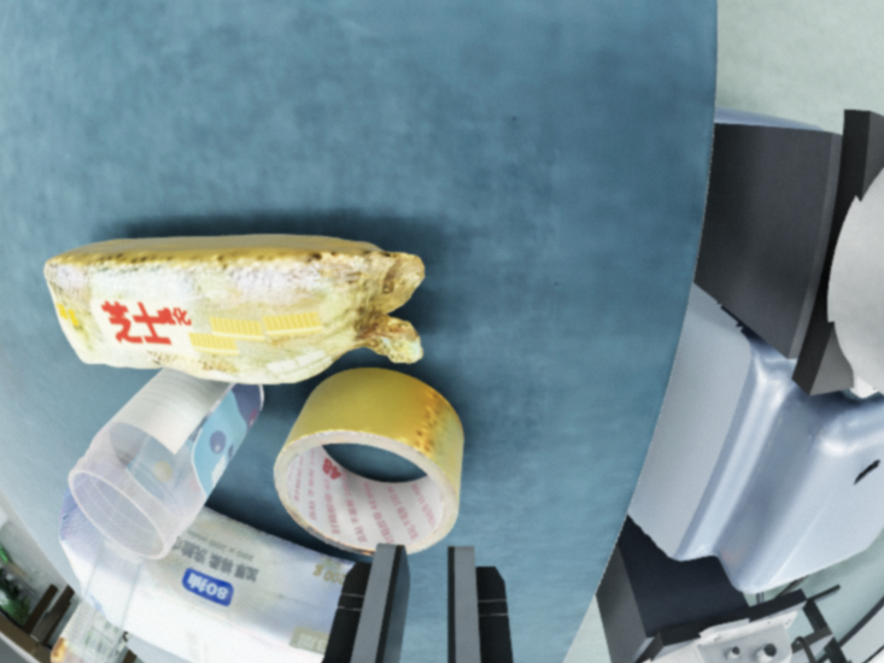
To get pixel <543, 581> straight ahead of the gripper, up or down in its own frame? down
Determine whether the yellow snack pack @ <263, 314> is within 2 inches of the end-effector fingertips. no
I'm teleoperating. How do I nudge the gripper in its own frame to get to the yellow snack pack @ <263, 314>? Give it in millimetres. left: 66 millimetres, up: 42 millimetres, forward: 77 millimetres
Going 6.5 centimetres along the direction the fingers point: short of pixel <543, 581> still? yes
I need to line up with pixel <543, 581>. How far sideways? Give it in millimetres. right: 70 millimetres
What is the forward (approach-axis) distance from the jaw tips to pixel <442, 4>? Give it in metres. 0.13 metres
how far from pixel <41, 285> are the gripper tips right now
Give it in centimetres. 31 centimetres
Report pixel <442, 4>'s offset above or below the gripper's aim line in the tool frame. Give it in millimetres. up: 161 millimetres
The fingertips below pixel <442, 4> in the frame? yes
